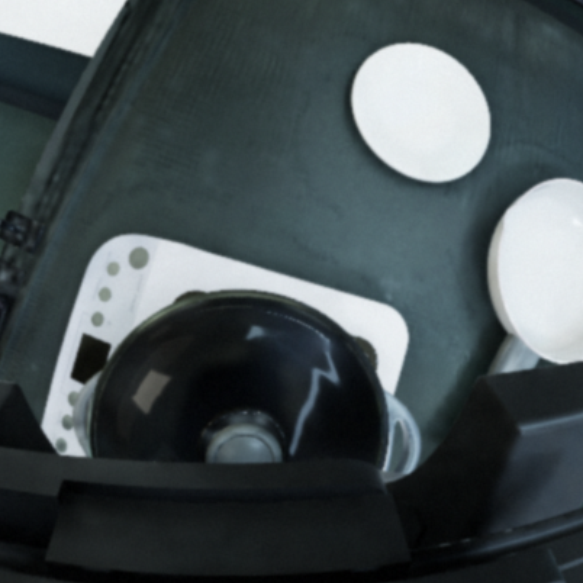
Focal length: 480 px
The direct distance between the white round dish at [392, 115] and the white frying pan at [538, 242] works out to 134 mm.
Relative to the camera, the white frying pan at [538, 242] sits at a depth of 304 mm.
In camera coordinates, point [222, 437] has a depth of 157 mm.
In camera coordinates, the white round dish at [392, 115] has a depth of 296 mm.
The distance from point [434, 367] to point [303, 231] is 119 mm.
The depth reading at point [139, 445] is 169 mm.
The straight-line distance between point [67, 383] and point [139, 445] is 101 mm.
